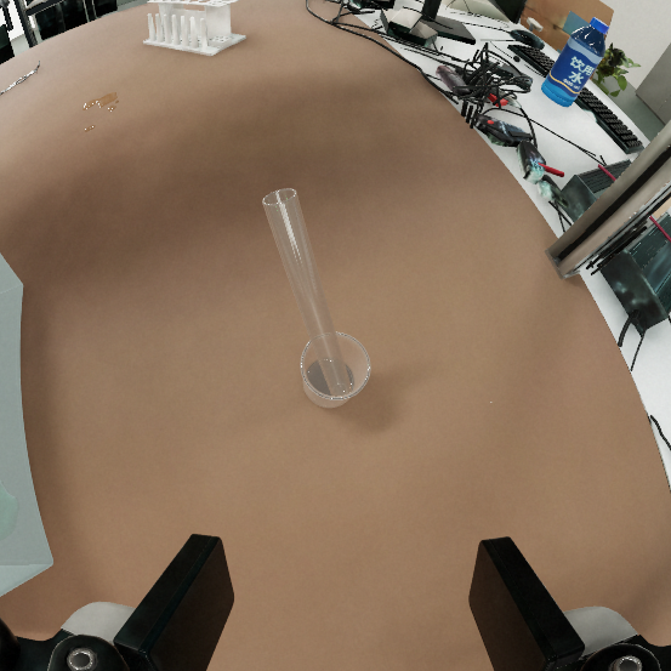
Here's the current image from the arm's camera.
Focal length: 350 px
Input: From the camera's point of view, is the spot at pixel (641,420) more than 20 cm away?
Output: yes
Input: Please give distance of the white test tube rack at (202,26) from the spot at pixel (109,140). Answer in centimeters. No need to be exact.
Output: My estimate is 29 cm.
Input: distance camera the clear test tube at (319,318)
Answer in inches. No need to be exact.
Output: About 9 in.
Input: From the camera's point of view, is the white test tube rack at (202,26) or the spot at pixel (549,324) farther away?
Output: Farther: the white test tube rack at (202,26)
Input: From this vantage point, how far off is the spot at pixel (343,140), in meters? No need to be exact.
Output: Roughly 0.41 m.
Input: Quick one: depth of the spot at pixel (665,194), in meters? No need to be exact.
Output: The spot at pixel (665,194) sits about 0.22 m away.
